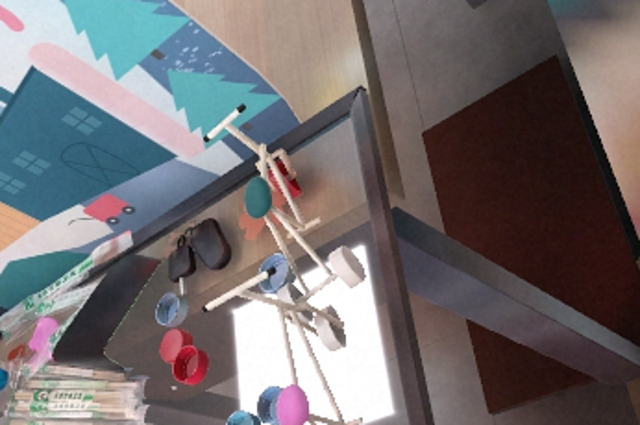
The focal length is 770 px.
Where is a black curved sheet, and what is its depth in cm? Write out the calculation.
Location: (102, 318)
Endpoints: (86, 367), (124, 256)
Apparent size = √((124 - 86)² + (367 - 256)²) = 117 px
True size ≈ 11.8 cm
Distance from the camera = focal length · true size / apparent size = 770 · 11.8 / 117 = 77.7 cm
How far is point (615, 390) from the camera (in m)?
1.19
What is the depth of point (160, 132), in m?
0.67
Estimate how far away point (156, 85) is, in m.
0.62
